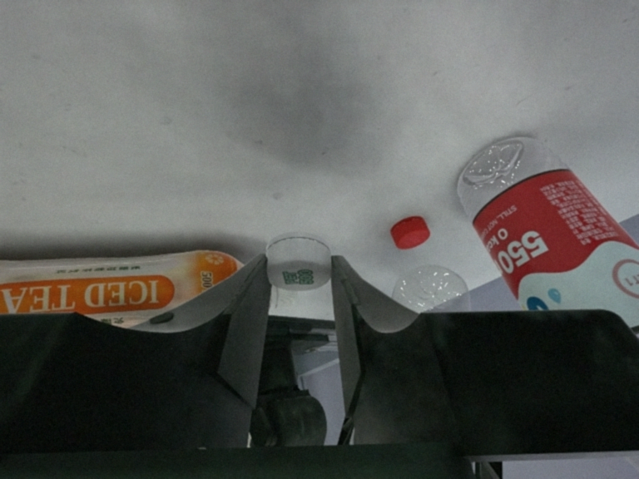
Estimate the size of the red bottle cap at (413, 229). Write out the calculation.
Physical span ≈ 3.1 cm
Edges: (393, 240), (426, 224)
Span in the image = √((426 - 393)² + (240 - 224)²) = 37 px
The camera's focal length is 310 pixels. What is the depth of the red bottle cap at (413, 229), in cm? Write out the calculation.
Distance = focal length · physical span / span in the image = 310 · 3.1 / 37 = 26.0 cm
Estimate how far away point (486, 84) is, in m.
0.167
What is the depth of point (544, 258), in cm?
16.9
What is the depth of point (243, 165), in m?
0.176
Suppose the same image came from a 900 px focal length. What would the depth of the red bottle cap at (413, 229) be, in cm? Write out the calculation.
Distance = focal length · physical span / span in the image = 900 · 3.1 / 37 = 75.4 cm
